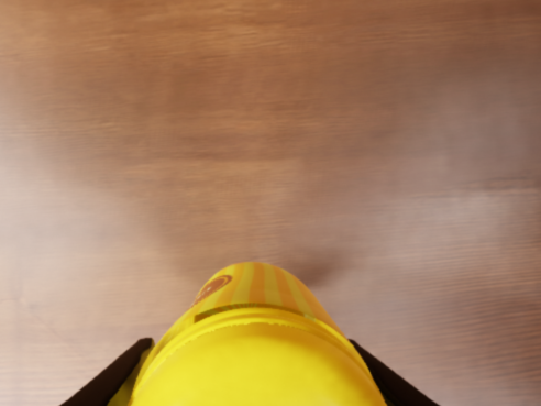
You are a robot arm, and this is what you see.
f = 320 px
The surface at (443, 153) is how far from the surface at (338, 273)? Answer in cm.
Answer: 8.9
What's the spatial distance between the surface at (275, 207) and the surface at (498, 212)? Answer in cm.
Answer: 12.5
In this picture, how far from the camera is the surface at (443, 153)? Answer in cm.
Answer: 18.9
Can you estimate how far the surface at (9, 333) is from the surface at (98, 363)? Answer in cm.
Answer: 5.2
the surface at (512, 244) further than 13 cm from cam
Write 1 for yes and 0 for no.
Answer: 1
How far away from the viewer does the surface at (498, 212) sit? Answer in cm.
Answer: 19.3
